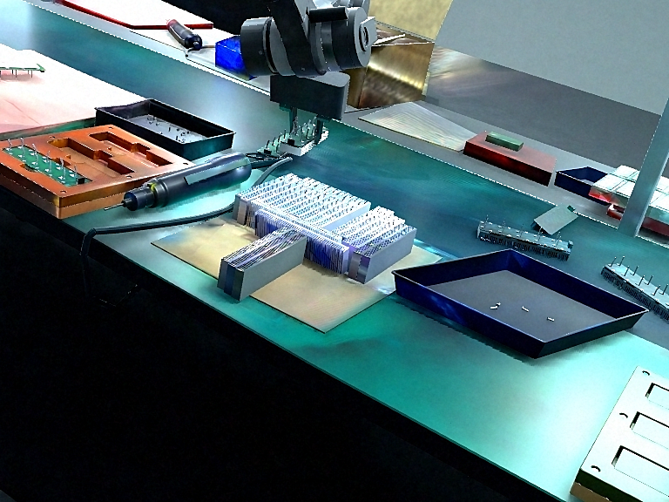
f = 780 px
The scene depth at the green circuit board at (300, 139) is 4.8 ft.
Relative to the camera, the tray at (513, 284) sits at a depth of 4.1 ft.
From the viewpoint of this photo, the dark electric screwdriver at (203, 182) is 4.2 ft away.
Straight-line distance, the tray at (513, 284) to the dark electric screwdriver at (203, 182): 1.7 ft.
The camera's distance to the beige cardboard sheet at (327, 303) comes out to 3.5 ft.
